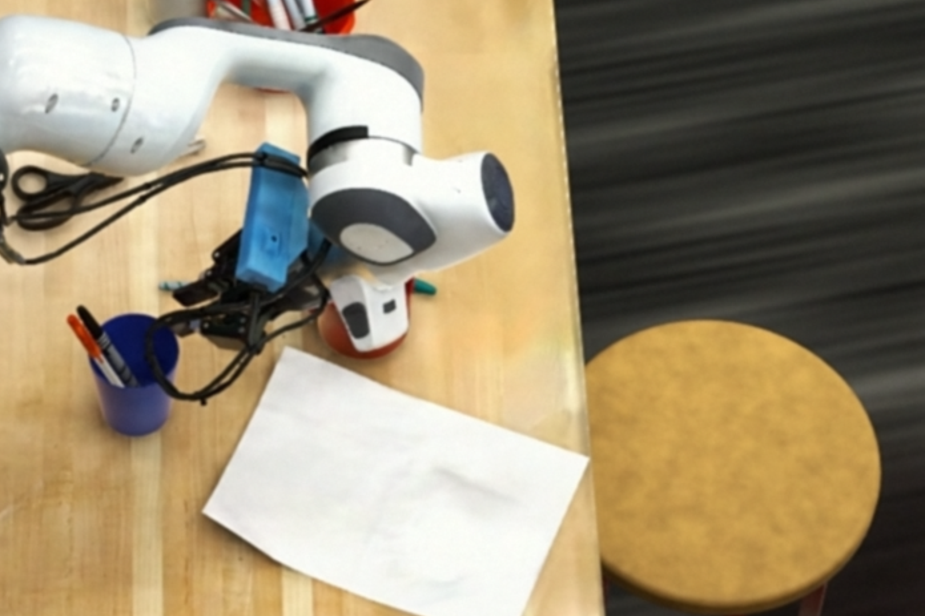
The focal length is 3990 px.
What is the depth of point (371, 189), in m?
3.250
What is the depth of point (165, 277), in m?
3.679
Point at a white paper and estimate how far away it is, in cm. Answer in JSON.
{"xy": [330, 495], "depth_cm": 354.7}
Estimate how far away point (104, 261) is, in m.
3.687
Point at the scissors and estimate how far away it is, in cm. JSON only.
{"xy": [56, 190], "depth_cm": 372.3}
